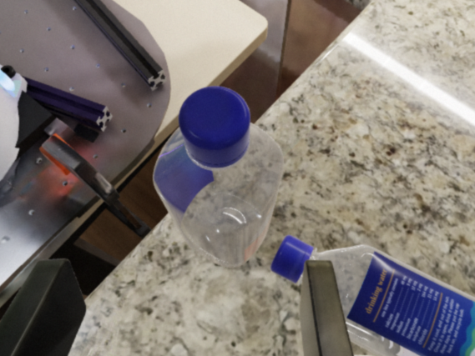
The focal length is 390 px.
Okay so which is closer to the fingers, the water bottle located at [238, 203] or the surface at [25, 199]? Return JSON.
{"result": "water bottle located at [238, 203]"}
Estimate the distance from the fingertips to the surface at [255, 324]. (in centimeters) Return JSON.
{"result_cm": 21}
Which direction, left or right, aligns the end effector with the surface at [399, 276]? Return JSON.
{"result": "right"}
